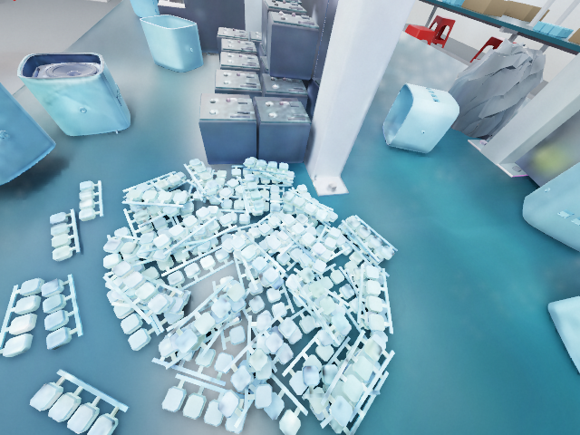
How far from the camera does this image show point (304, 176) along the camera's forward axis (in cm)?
26.6

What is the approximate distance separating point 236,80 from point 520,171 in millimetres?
471

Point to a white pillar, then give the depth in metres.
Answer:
(362, 42), 0.154 metres

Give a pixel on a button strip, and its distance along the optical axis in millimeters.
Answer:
(63, 410), 114 millimeters

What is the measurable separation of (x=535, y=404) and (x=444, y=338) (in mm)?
66

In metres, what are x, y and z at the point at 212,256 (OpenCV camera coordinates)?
(-0.070, 0.035, 0.185)

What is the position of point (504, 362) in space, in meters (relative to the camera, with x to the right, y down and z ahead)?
(0.172, 0.117, 0.163)

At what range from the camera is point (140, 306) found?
0.148 meters

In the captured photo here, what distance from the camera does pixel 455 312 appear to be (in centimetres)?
18.3

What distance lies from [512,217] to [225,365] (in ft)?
1.236

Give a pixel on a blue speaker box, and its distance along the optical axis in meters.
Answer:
[56, 83], 0.213 meters

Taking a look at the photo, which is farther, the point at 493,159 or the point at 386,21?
the point at 493,159

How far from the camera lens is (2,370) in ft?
0.407

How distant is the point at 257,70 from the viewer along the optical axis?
31.3cm

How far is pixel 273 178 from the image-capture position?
0.232m

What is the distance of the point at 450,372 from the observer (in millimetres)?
155

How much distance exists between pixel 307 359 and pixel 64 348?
16.2cm

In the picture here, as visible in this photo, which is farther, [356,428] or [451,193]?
[451,193]

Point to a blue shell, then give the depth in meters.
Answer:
[411, 118], 0.288 meters

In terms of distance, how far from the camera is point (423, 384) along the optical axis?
5.81 inches
